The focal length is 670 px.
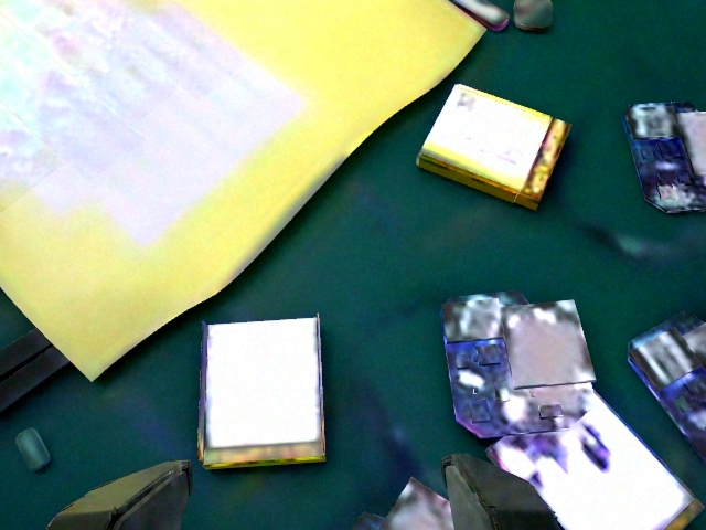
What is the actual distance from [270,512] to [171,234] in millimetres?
72

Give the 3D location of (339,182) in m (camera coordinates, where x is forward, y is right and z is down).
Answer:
(0.179, -0.004, -0.022)

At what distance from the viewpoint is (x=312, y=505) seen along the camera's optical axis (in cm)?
14.2

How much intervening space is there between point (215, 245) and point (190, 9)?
8.4 cm

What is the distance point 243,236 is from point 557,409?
0.276 feet

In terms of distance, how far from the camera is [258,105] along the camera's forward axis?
0.619ft

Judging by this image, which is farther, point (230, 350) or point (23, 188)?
point (23, 188)

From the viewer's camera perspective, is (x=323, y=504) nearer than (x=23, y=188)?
Yes

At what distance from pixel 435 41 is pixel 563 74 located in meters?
0.038

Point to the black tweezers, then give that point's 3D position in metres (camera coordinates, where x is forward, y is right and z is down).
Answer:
(34,360), at (0.155, -0.074, 0.022)

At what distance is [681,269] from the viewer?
16.5 centimetres

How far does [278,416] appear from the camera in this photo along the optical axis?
0.479 feet

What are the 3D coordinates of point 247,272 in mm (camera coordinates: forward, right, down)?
(167, -26, 2)

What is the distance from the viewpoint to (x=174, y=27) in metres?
0.202

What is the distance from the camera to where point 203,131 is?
185mm

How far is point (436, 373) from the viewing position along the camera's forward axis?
0.155m

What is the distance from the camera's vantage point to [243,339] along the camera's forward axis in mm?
154

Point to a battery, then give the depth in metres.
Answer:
[253,364], 0.151 metres

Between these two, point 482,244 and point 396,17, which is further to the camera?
point 396,17
